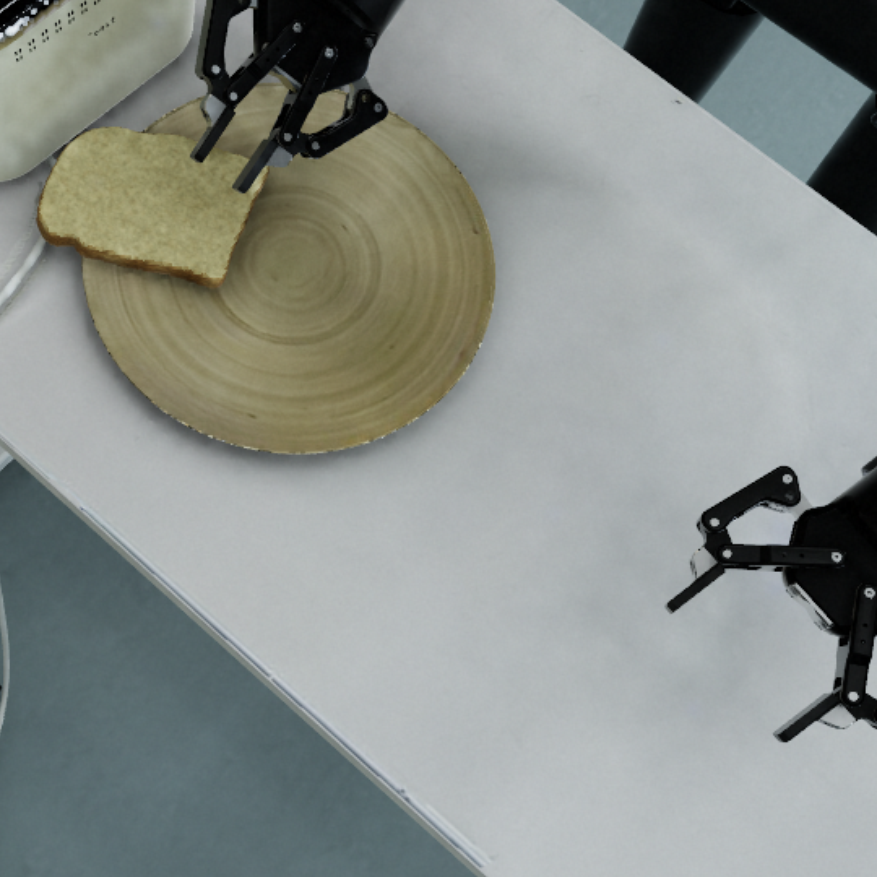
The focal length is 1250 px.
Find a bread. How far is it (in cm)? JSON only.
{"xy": [146, 229], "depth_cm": 90.1}
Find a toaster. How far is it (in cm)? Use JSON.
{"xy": [23, 30], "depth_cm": 80.1}
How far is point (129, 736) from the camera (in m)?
1.53
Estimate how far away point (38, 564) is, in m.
1.60
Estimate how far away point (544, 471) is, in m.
0.90
